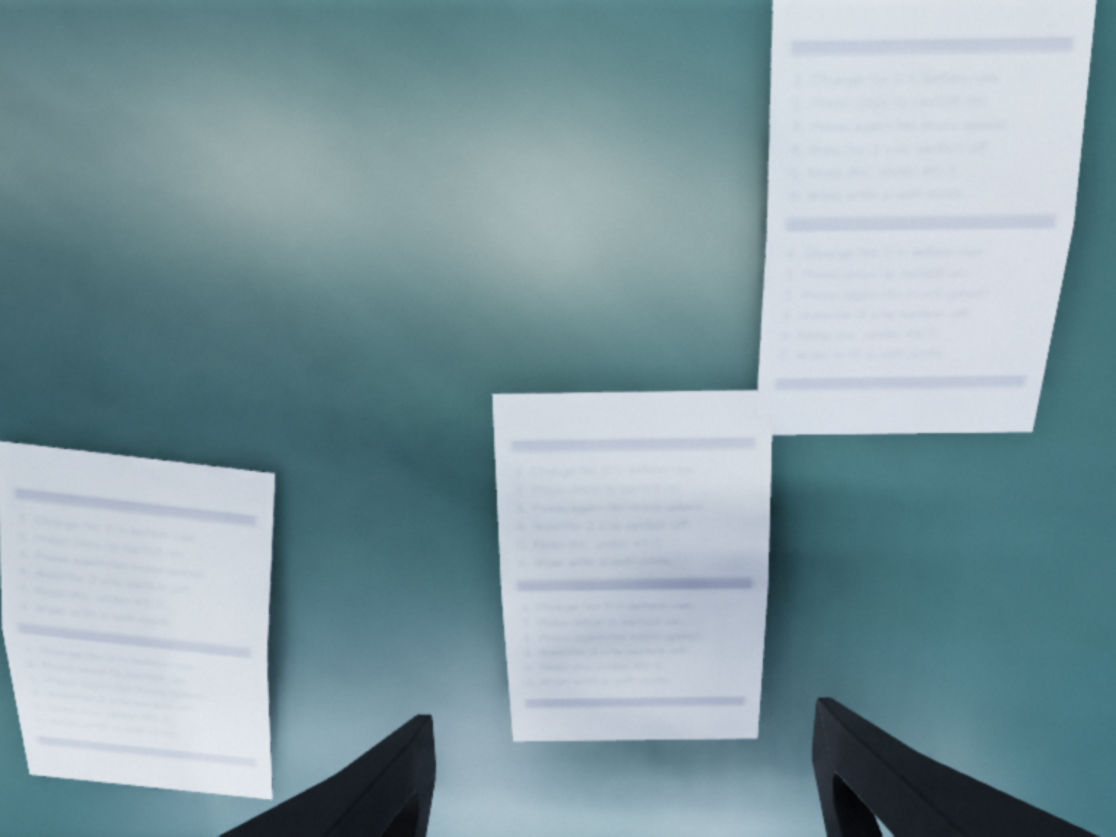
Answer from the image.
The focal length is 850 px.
Operator: Depth estimate for the white leaflet near column 121, row 640, please. [millimetres]
Robot: 187
Operator: Is the width of the white leaflet near column 121, row 640 above 23 mm? Return a boolean.
Robot: true
